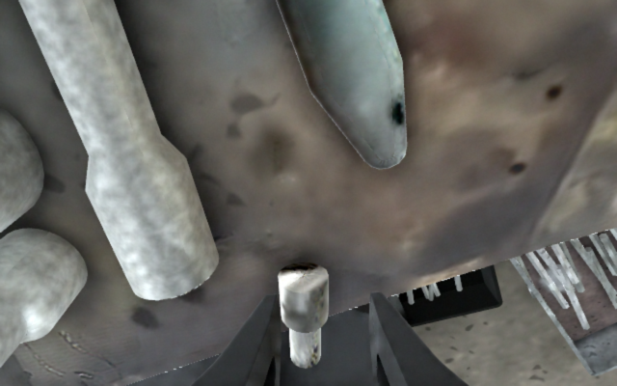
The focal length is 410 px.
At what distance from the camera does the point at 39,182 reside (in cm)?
10.6

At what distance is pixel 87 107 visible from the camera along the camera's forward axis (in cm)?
7.9

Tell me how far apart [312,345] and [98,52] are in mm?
94

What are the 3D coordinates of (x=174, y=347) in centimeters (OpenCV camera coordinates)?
(-4.5, 5.1, 13.6)

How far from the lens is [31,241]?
11.0cm

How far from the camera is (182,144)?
0.103 m

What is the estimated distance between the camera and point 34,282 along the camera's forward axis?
0.334ft

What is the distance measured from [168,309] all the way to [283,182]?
5.8 cm

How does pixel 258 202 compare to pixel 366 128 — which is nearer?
pixel 366 128

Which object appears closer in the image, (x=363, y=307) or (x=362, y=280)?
(x=362, y=280)

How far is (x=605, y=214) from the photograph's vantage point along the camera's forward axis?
0.367 ft

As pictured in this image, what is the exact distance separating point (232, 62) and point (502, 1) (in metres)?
0.060

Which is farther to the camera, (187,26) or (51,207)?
(51,207)

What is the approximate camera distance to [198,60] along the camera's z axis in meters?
0.094

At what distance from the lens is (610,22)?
0.295ft

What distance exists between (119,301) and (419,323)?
0.690 metres

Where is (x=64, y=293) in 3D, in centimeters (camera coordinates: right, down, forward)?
(-6.5, 2.7, 11.0)
